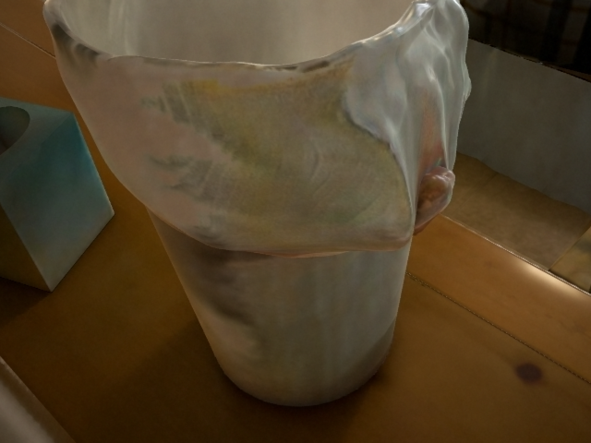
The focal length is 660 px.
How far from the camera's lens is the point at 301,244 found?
1.075 ft

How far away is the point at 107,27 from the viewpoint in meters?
0.370

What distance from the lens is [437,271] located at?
0.599 meters

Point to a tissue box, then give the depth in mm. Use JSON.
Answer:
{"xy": [52, 209], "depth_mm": 593}

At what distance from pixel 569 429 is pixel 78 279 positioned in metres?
0.443

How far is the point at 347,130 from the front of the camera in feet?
0.853

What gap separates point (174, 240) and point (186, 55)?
133mm

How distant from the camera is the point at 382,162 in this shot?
268 millimetres

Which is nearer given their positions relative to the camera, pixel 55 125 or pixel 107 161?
pixel 107 161

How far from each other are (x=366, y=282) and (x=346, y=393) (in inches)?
5.68

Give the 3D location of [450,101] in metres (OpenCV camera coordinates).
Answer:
(0.076, -0.059, 0.322)

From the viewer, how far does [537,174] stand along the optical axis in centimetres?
189.2

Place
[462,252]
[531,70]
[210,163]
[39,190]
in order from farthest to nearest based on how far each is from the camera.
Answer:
1. [531,70]
2. [462,252]
3. [39,190]
4. [210,163]

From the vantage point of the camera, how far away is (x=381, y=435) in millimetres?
494

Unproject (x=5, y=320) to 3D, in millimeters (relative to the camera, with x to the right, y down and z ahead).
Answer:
(-262, 90, 599)

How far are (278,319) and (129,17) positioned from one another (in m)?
0.205

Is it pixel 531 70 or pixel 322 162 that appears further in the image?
pixel 531 70

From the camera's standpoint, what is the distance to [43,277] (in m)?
0.603
